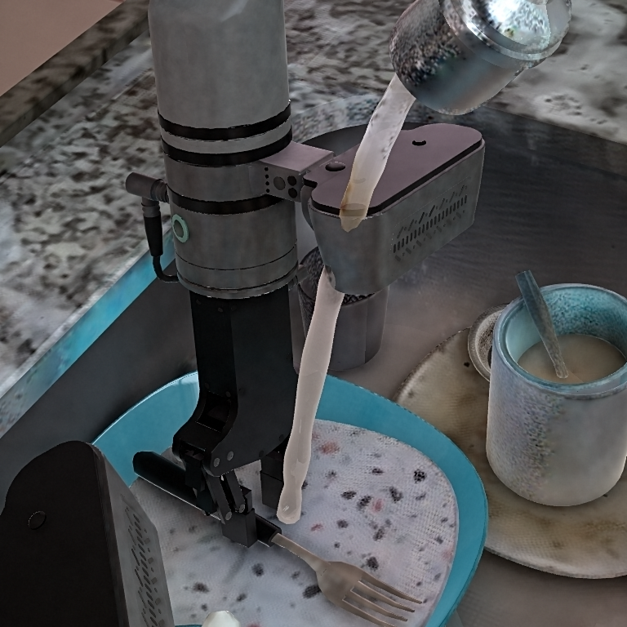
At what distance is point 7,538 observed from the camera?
380mm

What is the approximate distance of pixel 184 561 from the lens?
0.68 meters

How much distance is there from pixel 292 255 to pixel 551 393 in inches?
6.27

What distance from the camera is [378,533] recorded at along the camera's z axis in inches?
26.62

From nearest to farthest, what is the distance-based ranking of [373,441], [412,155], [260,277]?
[412,155], [260,277], [373,441]

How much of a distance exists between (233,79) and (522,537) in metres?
0.31

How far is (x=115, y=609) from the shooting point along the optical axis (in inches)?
13.46

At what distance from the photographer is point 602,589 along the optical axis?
687mm

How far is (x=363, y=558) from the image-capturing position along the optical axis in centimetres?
66.5

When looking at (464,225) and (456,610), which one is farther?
(456,610)

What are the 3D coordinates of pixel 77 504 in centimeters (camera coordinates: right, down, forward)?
(-6.8, 5.5, 37.5)

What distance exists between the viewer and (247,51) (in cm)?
52.7

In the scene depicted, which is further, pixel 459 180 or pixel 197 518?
pixel 197 518

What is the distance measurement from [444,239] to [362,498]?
0.644ft

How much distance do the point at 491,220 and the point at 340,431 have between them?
0.18 m

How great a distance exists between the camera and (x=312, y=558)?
0.65 m

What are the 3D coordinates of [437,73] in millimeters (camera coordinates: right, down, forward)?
(39, -75, 409)
